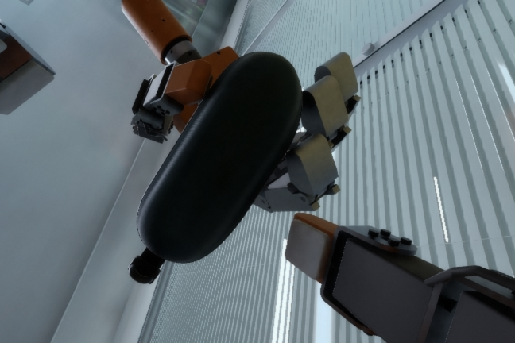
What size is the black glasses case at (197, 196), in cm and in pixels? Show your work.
True size ~ 17.4 cm
Edge pixels: (140, 283), (288, 60)
Size in pixels = sqrt((288 - 140)**2 + (283 - 60)**2) = 268 px
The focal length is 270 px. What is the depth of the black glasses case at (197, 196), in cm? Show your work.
Distance = focal length * true size / size in pixels = 270 * 17.4 / 268 = 17.5 cm
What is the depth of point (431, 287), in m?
0.09
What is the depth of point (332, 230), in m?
0.13
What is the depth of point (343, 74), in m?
0.23
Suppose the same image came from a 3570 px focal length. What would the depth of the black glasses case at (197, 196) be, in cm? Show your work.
Distance = focal length * true size / size in pixels = 3570 * 17.4 / 268 = 231.8 cm
